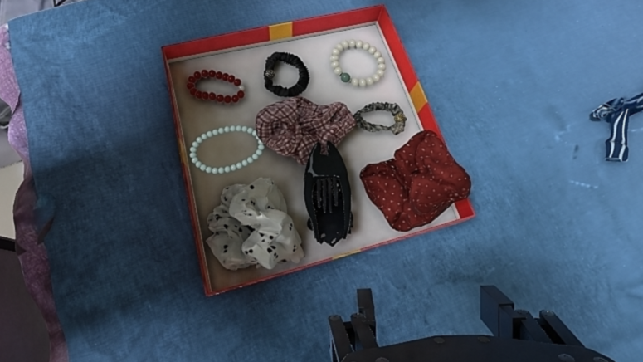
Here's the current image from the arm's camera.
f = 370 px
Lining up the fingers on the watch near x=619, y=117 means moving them 293 mm right and 108 mm up.
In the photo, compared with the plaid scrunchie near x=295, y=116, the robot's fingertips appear lower.
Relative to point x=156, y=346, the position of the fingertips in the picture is higher.
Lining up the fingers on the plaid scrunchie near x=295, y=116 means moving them 89 mm left and 106 mm up.
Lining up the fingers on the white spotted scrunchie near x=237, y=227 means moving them 136 mm left and 4 mm up.
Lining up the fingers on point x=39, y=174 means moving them 341 mm left and 48 mm up.
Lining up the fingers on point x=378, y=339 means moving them 7 mm left and 105 mm down.
